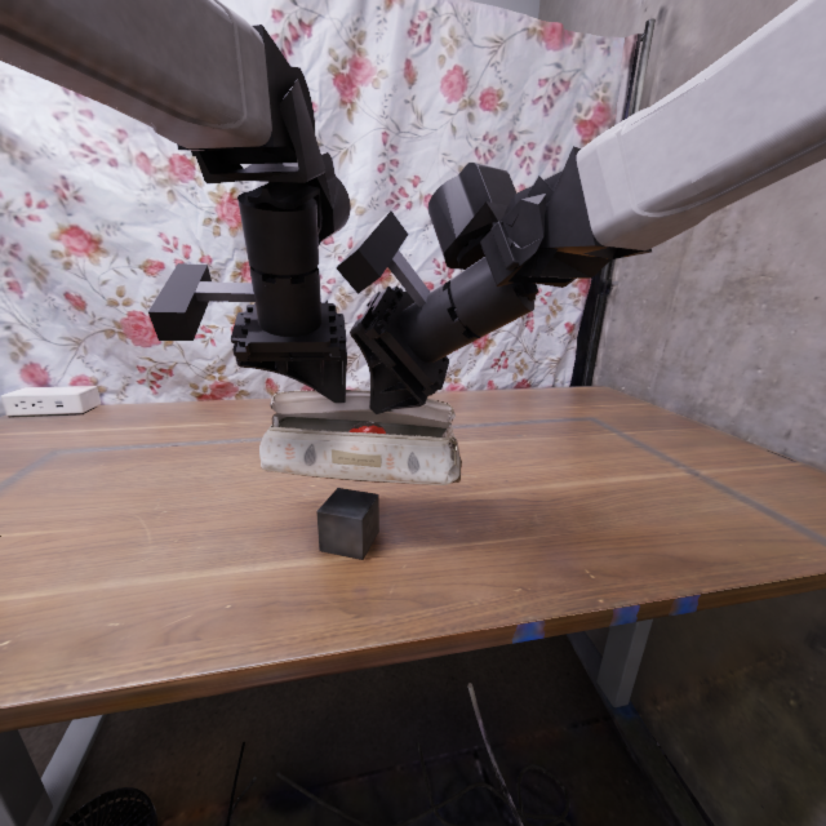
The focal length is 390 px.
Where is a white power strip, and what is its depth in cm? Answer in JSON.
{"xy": [34, 402], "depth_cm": 79.8}
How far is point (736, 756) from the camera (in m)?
0.81
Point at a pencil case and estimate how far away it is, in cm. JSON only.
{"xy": [307, 417], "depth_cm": 46.3}
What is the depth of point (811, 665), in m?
0.68
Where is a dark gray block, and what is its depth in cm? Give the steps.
Pixel: (342, 514)
Opposite edges: (342, 555), (353, 490)
Span in the image = √((353 − 342)² + (555 − 490)²) = 66 px
Physical span ≈ 7.1 cm
Depth = focal length × physical span / span in the image = 390 × 7.1 / 66 = 42.0 cm
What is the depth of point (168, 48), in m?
0.17
